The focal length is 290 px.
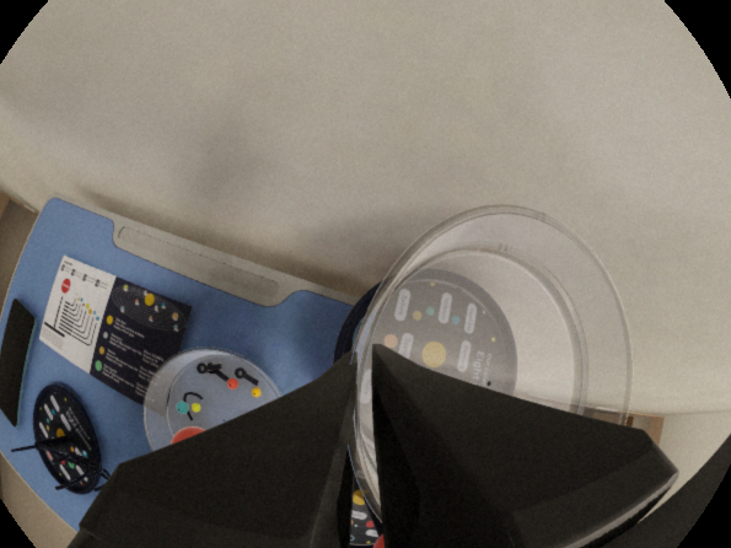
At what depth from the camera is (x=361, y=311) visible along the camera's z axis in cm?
17.1

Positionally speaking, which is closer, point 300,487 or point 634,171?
point 300,487

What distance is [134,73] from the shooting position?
82 mm

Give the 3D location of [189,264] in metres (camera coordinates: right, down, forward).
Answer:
(-0.167, -0.010, 0.238)

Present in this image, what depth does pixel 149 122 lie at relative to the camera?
0.117 m

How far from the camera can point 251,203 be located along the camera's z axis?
185 millimetres

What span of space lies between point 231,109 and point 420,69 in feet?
0.276

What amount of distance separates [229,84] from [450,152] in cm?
9.4

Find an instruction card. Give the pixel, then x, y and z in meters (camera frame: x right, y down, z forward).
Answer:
(121, 352), at (-0.231, 0.073, 0.195)

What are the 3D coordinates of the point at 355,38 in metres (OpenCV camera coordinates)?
(-0.002, -0.071, 0.066)

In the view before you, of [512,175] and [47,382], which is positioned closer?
[512,175]

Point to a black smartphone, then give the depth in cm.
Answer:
[32, 316], 16.7 cm

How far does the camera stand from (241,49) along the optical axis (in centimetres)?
7.4

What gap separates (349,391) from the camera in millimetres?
45

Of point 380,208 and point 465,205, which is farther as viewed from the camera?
point 380,208

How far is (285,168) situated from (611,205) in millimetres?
156

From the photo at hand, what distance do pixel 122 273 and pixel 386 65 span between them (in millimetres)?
299

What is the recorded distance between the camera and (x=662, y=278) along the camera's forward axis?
0.105m

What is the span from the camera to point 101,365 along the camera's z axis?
7.31 inches
